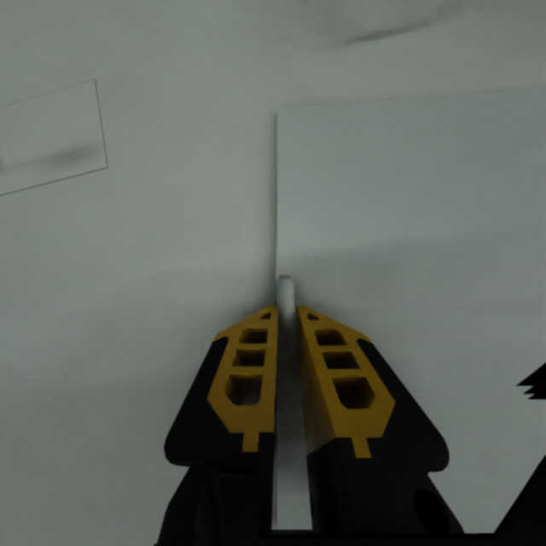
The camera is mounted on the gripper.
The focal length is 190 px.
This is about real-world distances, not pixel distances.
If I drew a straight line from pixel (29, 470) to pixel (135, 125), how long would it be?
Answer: roughly 23.6 centimetres
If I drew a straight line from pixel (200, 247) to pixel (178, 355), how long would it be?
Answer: roughly 6.8 centimetres
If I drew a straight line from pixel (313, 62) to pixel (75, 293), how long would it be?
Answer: roughly 21.3 centimetres
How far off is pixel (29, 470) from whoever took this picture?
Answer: Approximately 12.2 centimetres.
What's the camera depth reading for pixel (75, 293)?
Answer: Around 12.5 centimetres.
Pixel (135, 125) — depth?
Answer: 12.6 centimetres or so.
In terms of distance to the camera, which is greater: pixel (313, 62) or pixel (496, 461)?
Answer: I'd go with pixel (313, 62).
